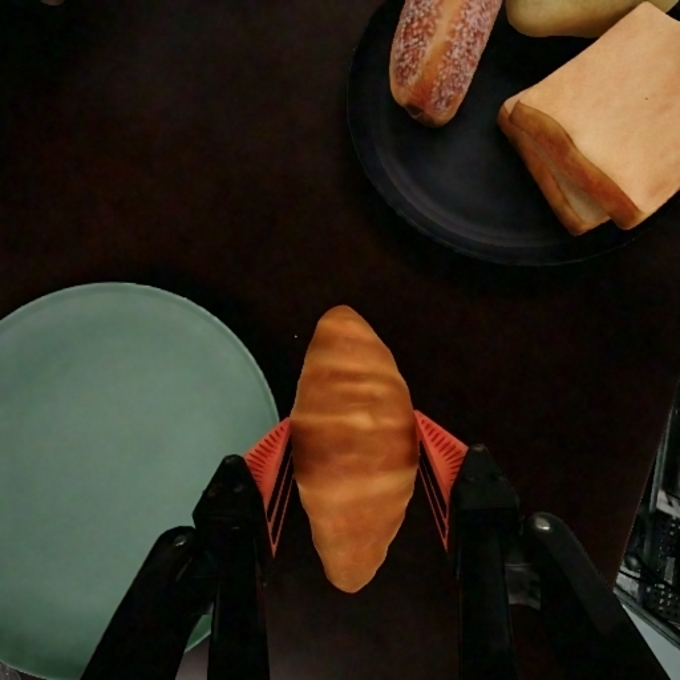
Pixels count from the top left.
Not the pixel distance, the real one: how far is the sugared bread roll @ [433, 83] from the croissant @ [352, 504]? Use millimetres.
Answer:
265 millimeters
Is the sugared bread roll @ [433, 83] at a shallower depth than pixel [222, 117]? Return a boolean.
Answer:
true
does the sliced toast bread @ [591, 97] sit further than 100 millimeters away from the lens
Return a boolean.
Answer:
true
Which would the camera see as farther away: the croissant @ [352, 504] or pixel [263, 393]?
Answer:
pixel [263, 393]
